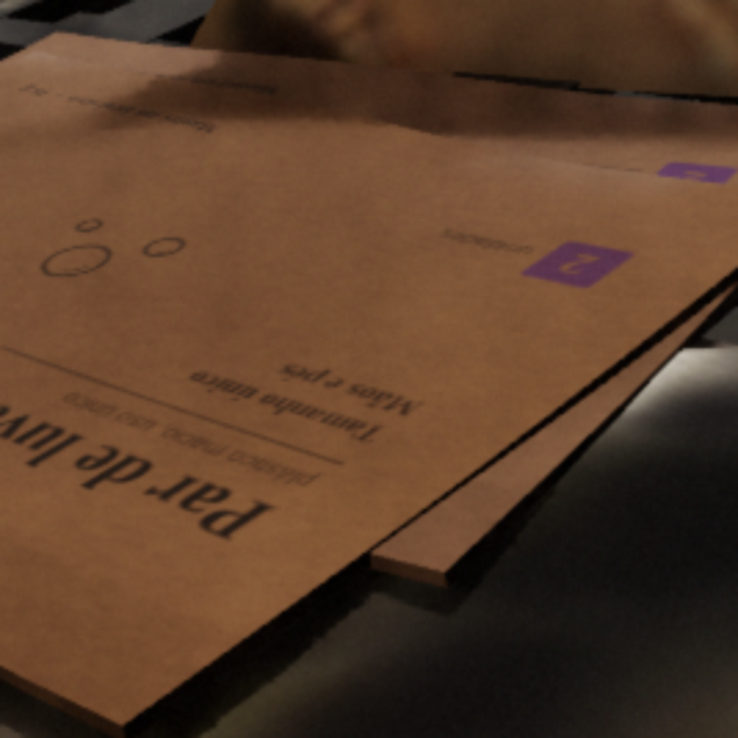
Which is closer to the camera if you compare point (211, 554) and point (565, 208)? Answer in JSON.
=> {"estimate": "point (211, 554)"}
camera to point (609, 142) distance pls
Give it in centimeters. Answer in JSON.
=> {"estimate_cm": 26.2}
How far into the scene is point (620, 56), counting from the camera (centimeters)? Answer in JSON.
=> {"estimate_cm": 28.9}
Camera-to-point (642, 468) range (centimeters)? Answer in JSON.
=> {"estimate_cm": 18.0}
How far does point (648, 432) lie from the point of view of this shot (centimeters)? Answer in JSON.
=> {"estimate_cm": 18.6}
Point (291, 228) — depth (centimeters)? Answer in JSON.
=> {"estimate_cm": 24.6}
